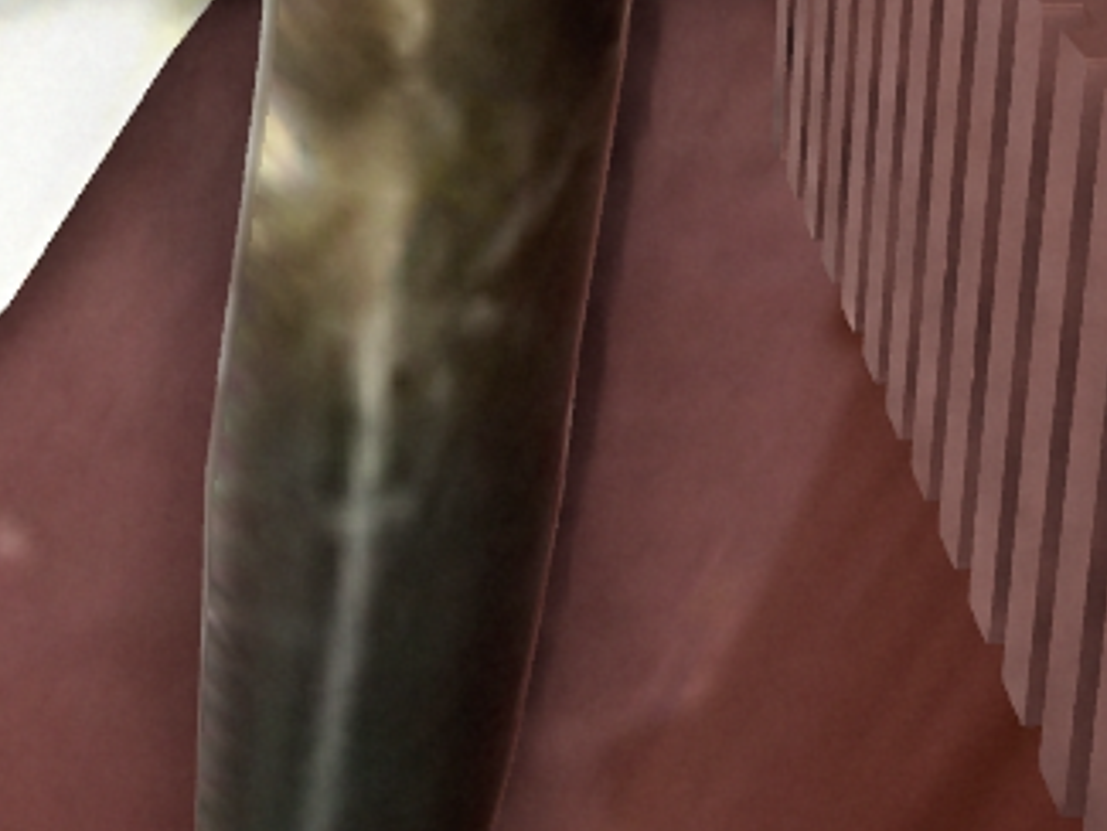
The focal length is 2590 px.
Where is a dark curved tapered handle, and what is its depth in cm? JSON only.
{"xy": [509, 5], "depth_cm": 10.9}
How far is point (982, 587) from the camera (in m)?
0.07
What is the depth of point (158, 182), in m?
0.13
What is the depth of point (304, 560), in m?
0.12
